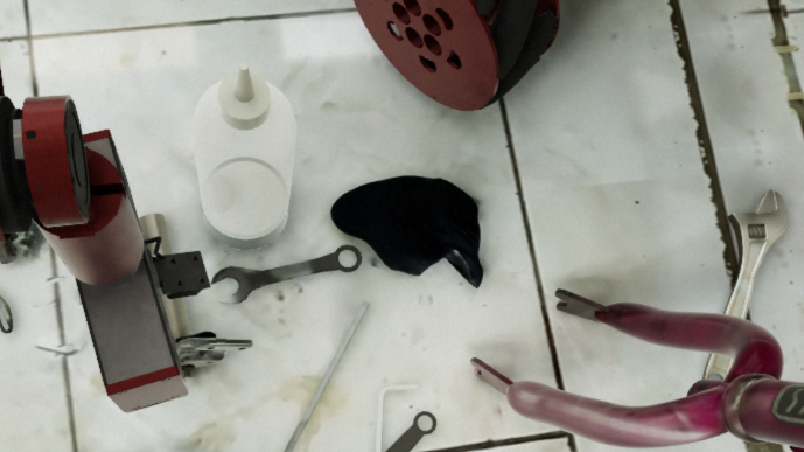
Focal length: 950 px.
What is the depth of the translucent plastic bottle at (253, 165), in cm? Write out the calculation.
Physical size: about 6.9 cm
Endpoints: (196, 165), (292, 165)
Size in the image = 292 - 196 = 96 px
Depth = focal length * physical size / size in the image = 950 * 6.9 / 96 = 68.3 cm
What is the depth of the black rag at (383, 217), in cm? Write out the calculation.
Physical size: about 13.1 cm
Endpoints: (331, 207), (480, 237)
Size in the image = sqrt((480 - 331)^2 + (237 - 207)^2) = 152 px
Depth = focal length * physical size / size in the image = 950 * 13.1 / 152 = 81.9 cm
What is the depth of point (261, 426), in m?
0.779
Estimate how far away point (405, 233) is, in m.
0.808
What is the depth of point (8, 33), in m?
0.829
